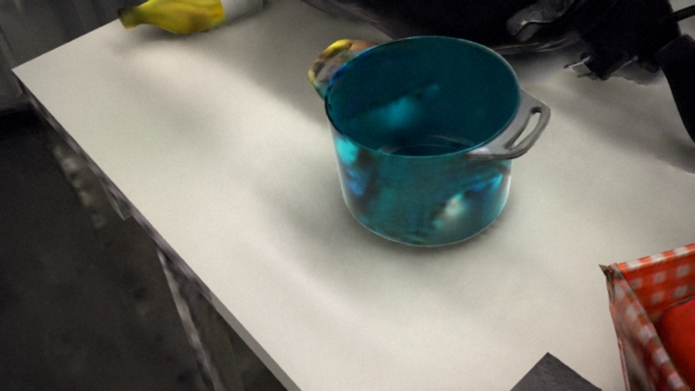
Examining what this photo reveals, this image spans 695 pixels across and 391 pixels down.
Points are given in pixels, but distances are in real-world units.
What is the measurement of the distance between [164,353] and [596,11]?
41.18 inches

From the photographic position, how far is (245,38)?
2.078 ft

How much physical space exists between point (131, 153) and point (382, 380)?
26.9 cm

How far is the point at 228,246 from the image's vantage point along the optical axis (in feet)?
1.526

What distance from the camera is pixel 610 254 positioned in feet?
1.403

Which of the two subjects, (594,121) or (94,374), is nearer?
(594,121)

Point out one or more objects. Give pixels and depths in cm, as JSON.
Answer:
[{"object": "teal pot", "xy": [401, 143], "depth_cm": 50.9}]

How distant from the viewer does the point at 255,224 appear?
0.476 m

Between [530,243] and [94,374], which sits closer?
[530,243]

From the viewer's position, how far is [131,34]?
0.658 m

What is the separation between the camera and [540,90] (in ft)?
1.773

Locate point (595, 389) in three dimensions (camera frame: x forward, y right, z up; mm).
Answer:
(369, 126, -98)

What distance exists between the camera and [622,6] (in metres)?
0.543

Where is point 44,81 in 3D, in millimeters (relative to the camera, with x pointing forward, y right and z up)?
(620, -257, 97)

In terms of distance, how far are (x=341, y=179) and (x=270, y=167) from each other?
85 mm

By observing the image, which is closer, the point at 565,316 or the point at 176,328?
the point at 565,316

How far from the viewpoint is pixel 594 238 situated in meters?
0.437

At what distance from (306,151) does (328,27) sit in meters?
0.159
